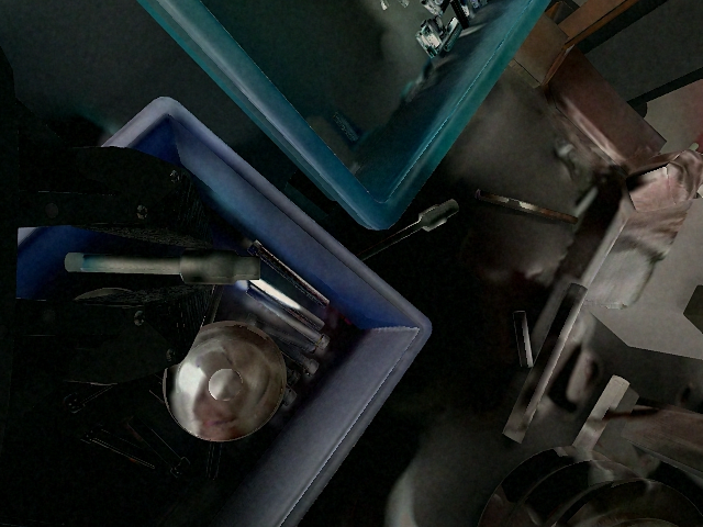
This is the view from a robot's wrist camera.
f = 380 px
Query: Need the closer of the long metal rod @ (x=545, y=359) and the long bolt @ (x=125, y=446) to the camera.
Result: The long bolt is closer.
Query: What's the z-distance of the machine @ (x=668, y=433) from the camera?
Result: That's 13.1 in.
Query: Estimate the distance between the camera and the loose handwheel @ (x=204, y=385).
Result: 9.3 in, roughly.
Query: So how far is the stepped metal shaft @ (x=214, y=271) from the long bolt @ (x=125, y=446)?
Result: Around 5.6 in.
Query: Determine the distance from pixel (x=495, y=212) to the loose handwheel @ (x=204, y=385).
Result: Somewhere around 10.5 in.
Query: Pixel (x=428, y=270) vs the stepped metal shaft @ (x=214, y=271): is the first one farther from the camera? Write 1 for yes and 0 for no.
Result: 1
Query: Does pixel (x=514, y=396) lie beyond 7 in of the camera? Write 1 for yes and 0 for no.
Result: 1
